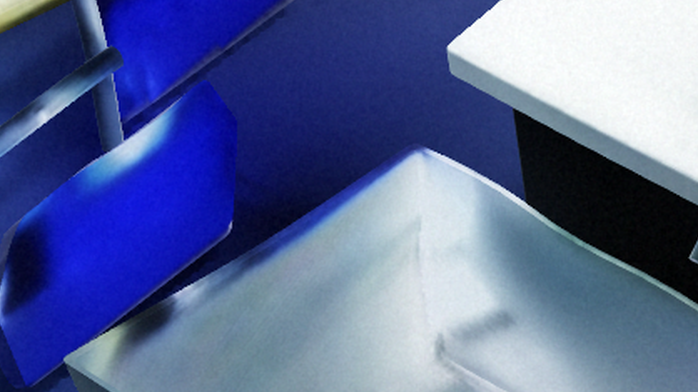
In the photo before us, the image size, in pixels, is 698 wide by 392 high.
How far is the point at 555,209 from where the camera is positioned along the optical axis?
2.993 metres

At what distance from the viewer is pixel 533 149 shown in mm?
2931

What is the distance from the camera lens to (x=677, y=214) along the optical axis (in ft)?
8.967

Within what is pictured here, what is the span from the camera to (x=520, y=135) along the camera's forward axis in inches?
115.65

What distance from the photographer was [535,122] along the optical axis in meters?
2.879

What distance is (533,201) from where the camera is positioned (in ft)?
9.939

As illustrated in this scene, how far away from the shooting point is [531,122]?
9.471 feet
